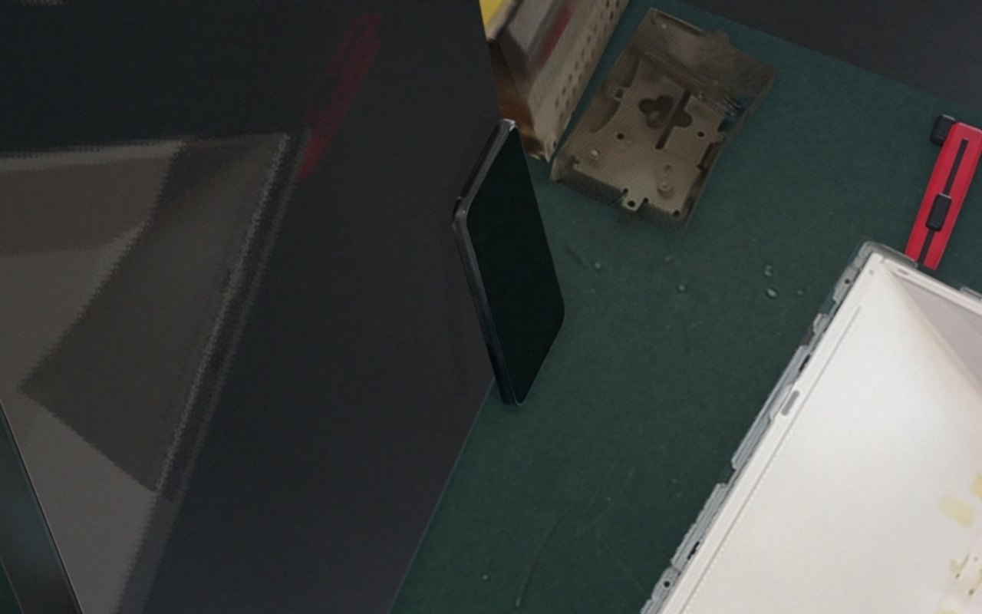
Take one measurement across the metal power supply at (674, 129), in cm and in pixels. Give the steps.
Physical size: about 8.1 cm
Edge pixels: (601, 83), (718, 157)
Size in pixels = sqrt((718 - 601)^2 + (157 - 83)^2) = 138 px
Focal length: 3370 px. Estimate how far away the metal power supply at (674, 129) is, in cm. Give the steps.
Depth = focal length * physical size / size in pixels = 3370 * 8.1 / 138 = 197.8 cm
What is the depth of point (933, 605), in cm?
175.1
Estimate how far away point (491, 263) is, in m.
1.744
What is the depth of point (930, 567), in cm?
176.0
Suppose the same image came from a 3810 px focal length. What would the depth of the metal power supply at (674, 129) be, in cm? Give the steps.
Depth = focal length * physical size / size in pixels = 3810 * 8.1 / 138 = 223.6 cm
